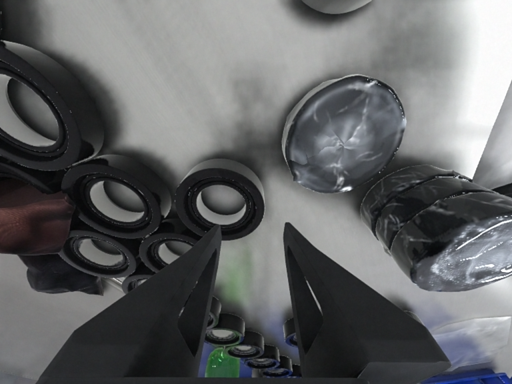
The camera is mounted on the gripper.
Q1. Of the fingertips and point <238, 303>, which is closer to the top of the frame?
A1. the fingertips

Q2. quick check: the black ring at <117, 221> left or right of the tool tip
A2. left

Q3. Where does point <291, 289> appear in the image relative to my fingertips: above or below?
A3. below

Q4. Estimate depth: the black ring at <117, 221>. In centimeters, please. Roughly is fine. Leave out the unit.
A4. 15

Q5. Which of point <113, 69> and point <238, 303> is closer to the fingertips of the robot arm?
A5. point <113, 69>

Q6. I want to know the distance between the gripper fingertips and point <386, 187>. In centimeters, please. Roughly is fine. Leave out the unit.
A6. 11

